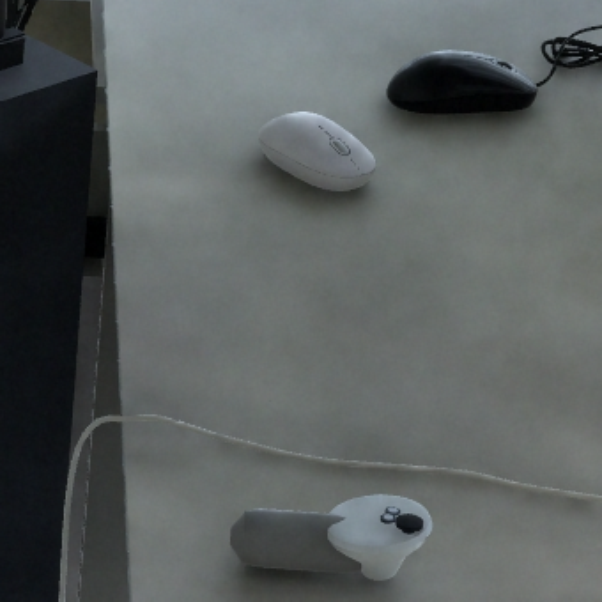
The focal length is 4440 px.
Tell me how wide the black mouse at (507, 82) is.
Best guess: 0.05 m.
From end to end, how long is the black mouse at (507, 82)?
Roughly 0.11 m.
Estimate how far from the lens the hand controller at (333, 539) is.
It's about 2.67 m away.
